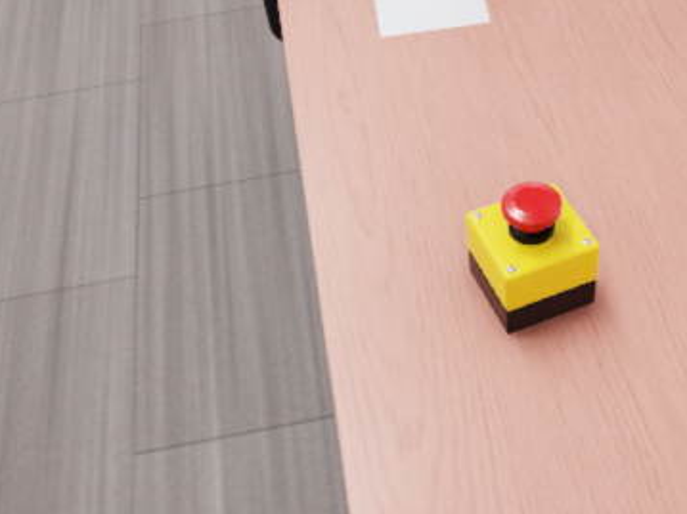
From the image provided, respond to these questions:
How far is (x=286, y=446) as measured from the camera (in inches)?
58.00

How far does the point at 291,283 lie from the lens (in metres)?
1.710

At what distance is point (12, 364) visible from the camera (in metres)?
1.678

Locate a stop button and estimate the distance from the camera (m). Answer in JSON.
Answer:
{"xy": [525, 258], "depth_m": 0.599}

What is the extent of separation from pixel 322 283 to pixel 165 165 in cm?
135.3

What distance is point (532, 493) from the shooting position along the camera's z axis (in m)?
0.547

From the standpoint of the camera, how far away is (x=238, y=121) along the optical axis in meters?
2.050

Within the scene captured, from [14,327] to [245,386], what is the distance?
0.461 metres

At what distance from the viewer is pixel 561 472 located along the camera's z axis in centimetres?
55.3

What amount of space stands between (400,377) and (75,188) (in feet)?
4.864

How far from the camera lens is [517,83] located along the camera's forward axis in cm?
81.6

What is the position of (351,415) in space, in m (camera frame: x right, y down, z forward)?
(0.006, 0.104, 0.607)

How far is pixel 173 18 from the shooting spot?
7.709 ft

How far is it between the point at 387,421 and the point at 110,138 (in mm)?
1594

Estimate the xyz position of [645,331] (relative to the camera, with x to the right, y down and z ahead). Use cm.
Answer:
(20.5, 5.0, 61.6)
